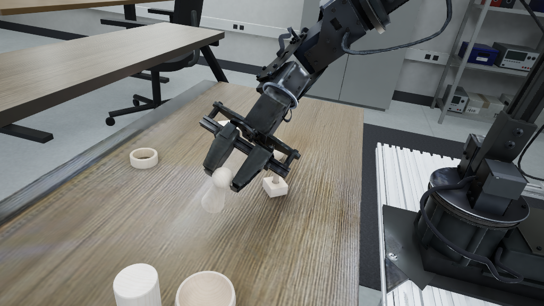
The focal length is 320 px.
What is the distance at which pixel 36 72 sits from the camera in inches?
16.68

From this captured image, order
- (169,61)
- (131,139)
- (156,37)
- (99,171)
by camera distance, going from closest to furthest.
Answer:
1. (99,171)
2. (131,139)
3. (156,37)
4. (169,61)

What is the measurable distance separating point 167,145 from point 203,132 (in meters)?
0.081

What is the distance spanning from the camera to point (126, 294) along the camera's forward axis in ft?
0.689

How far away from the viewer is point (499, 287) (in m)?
0.360

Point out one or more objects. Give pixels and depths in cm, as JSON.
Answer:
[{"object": "wooden ring", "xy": [146, 161], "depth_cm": 48.6}, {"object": "wooden square block", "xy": [282, 190], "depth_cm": 46.5}]

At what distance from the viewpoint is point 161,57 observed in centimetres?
57.4

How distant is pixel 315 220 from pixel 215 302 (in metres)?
0.196

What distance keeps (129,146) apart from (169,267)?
0.278 metres

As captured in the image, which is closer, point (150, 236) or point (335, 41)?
point (335, 41)

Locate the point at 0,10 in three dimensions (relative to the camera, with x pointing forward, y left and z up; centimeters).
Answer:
(143.1, 121.9, 63.7)

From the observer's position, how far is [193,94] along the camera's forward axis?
79.4 cm

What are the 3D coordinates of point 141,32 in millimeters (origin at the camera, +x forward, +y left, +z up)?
(717, 294, 271)

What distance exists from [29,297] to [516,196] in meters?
0.462

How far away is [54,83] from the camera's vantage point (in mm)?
396

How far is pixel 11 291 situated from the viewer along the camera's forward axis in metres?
0.297

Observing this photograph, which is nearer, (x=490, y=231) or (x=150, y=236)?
(x=490, y=231)

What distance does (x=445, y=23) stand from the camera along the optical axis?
28.7 centimetres
